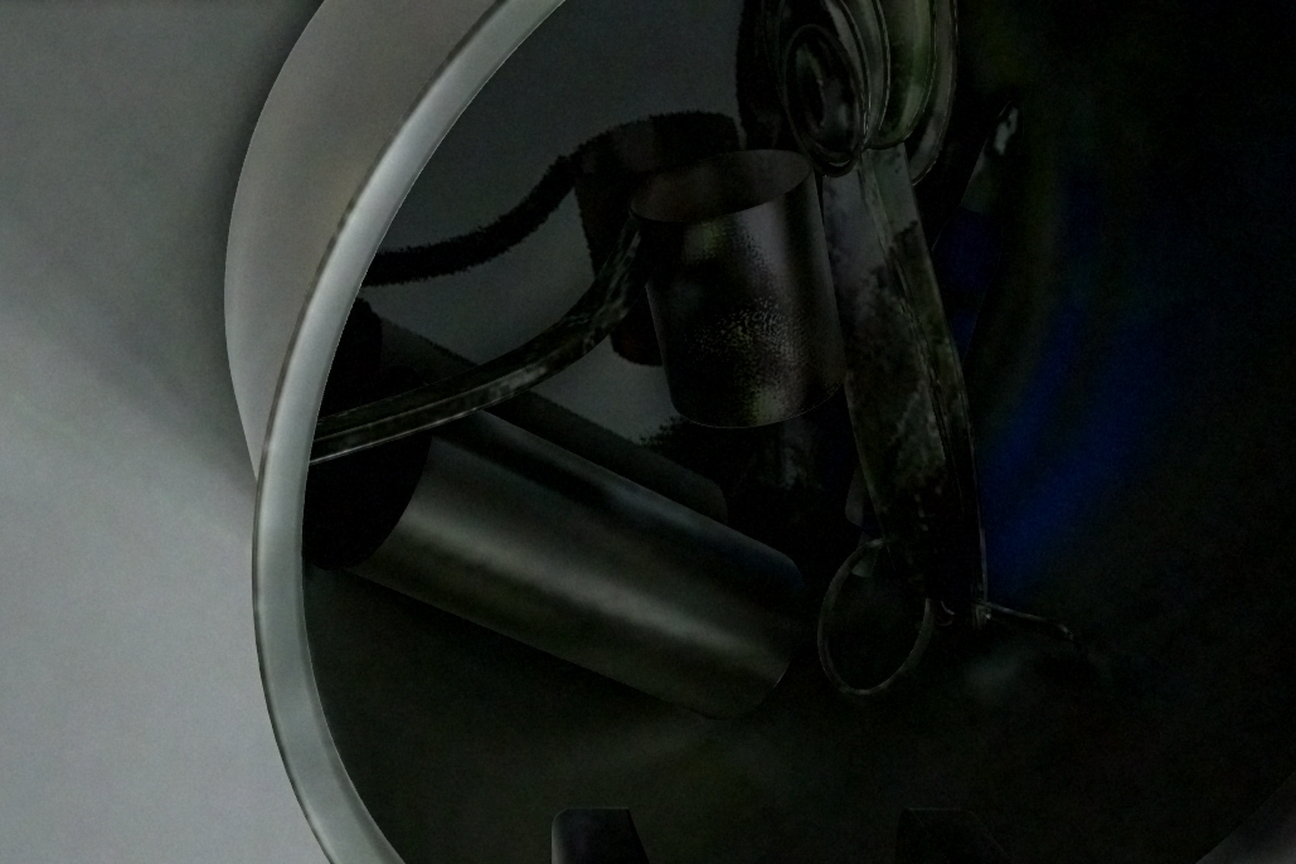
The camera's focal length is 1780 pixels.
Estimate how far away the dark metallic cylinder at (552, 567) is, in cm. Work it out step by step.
Physical span ≈ 3.2 cm
Endpoints: (524, 643), (593, 463)
Apparent span = √((593 − 524)² + (643 − 463)²) = 193 px
Distance = focal length × physical span / apparent span = 1780 × 3.2 / 193 = 29.5 cm
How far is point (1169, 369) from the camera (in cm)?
29.9
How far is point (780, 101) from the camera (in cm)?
30.0
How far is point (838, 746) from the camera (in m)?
0.31
